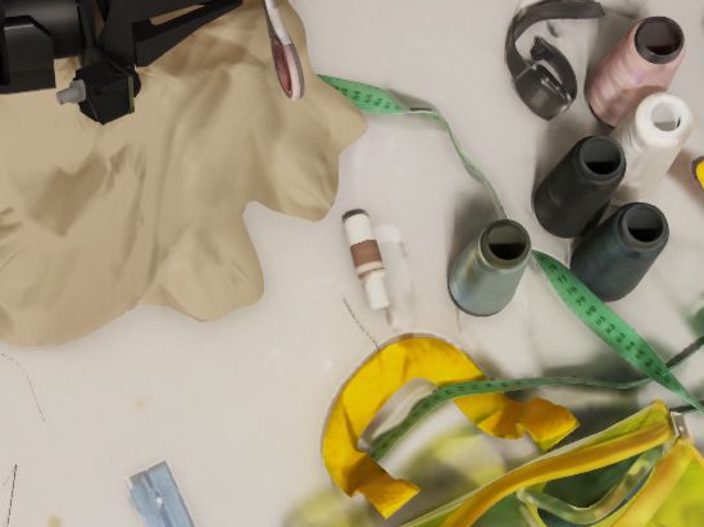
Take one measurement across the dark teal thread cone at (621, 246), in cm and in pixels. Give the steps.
True size ≈ 4.5 cm
Edge pixels: (599, 224), (646, 271)
Size in the image = √((646 - 599)² + (271 - 224)²) = 66 px
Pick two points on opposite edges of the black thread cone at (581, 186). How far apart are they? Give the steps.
True size ≈ 4.8 cm
Edge pixels: (556, 164), (606, 208)
Size in the image = √((606 - 556)² + (208 - 164)²) = 67 px
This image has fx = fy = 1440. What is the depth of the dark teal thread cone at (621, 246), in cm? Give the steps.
Distance = focal length × true size / size in the image = 1440 × 4.5 / 66 = 98.2 cm
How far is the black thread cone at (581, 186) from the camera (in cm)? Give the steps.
Distance = focal length × true size / size in the image = 1440 × 4.8 / 67 = 103.2 cm
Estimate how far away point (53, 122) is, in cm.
102.2
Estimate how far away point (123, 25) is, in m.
0.853
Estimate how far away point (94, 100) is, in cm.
79.6
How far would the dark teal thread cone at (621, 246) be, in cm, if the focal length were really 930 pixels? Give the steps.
Distance = focal length × true size / size in the image = 930 × 4.5 / 66 = 63.4 cm
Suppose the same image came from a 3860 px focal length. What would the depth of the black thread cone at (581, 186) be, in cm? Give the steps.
Distance = focal length × true size / size in the image = 3860 × 4.8 / 67 = 276.5 cm
